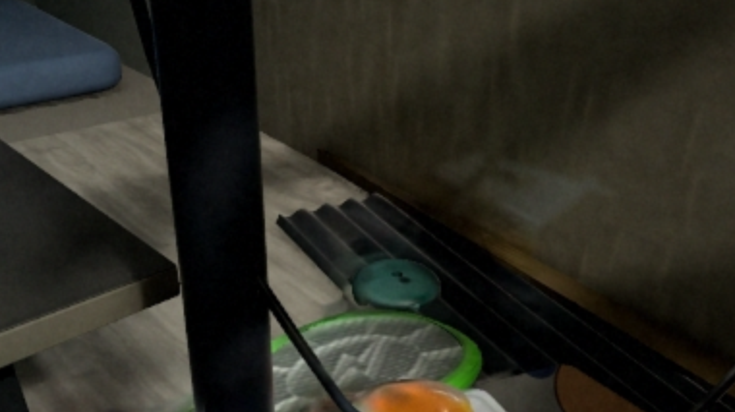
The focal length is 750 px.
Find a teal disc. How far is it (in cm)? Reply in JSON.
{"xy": [387, 281], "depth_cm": 78.9}
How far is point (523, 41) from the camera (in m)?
0.76
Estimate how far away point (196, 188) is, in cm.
29.2
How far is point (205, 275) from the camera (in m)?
0.31
